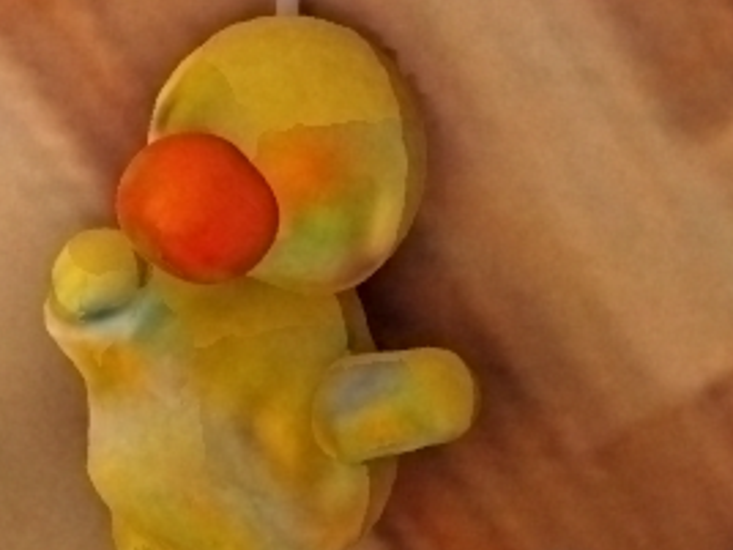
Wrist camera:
Please compute the straight-line distance between the yellow plush toy at x=250, y=357 and the point at x=244, y=121.
(A) 0.6 inches (B) 0.3 inches (C) 1.0 inches
C
Distance from camera to the point at x=679, y=493: does it exceed 4 inches?
(A) No (B) Yes
B
What is the distance between the point at x=116, y=4 and the point at x=222, y=58, measured point to point?
(A) 0.9 inches (B) 1.5 inches (C) 4.6 inches (D) 2.7 inches
A
Say the depth of the yellow plush toy at x=250, y=357.
(A) 6.4 inches (B) 3.4 inches
A
At what distance from the camera does the point at x=222, y=58 appear?
(A) 9.9 inches (B) 6.3 inches
B
How long would a straight line from the point at x=679, y=493 to the point at x=151, y=461 be?
(A) 0.8 inches (B) 1.2 inches (C) 3.1 inches (D) 2.0 inches
C
Checking: how far is the point at x=244, y=121 from my camera right now?
(A) 6.1 inches (B) 2.8 inches
A
Calculate the distance from the point at x=529, y=409 to the point at x=441, y=233.
(A) 1.7 inches (B) 2.7 inches (C) 1.1 inches
C
